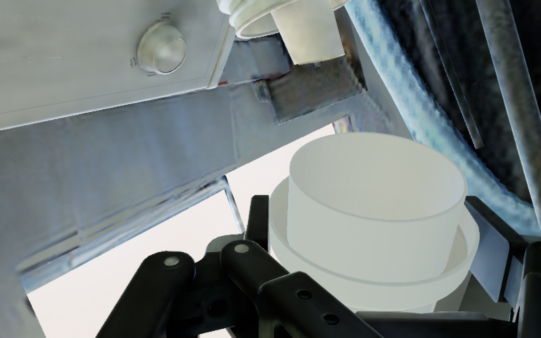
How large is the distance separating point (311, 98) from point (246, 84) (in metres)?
0.26

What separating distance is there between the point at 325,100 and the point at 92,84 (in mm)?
1011

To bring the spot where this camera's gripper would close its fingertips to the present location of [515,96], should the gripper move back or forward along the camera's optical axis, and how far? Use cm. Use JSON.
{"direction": "forward", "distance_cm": 25.3}

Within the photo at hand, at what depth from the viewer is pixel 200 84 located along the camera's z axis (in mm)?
597

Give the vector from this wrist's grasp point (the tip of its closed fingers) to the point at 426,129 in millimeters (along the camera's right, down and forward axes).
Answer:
(153, -65, 330)

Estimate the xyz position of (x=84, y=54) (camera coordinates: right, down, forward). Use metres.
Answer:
(-0.188, -0.115, 0.414)

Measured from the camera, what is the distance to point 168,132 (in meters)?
0.92

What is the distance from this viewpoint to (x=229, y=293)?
0.361 feet

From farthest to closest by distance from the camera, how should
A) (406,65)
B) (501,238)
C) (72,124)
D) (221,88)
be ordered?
(221,88), (72,124), (406,65), (501,238)

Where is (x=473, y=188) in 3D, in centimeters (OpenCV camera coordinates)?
(23.9, 2.3, 48.2)

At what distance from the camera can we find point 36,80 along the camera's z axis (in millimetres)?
392

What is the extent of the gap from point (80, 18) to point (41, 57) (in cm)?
5.1

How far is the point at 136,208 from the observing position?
32.40 inches

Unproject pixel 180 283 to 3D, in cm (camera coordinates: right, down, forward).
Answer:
(-2.2, 2.8, 10.1)

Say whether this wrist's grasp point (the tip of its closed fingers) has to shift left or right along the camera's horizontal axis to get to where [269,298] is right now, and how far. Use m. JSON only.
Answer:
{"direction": "left", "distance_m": 0.036}

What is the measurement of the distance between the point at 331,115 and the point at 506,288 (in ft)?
4.59

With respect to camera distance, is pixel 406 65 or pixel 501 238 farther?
pixel 406 65

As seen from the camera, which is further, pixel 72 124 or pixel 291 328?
pixel 72 124

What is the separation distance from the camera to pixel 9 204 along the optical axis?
2.139ft

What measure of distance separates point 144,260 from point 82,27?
358 millimetres

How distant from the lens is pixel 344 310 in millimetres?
82

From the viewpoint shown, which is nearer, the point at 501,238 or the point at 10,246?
the point at 501,238

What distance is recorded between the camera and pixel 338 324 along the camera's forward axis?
7.9cm

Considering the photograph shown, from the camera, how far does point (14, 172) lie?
0.67 m

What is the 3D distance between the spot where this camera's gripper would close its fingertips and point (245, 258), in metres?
0.07

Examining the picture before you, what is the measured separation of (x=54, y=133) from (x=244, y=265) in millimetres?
729

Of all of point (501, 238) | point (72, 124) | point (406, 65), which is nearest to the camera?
point (501, 238)
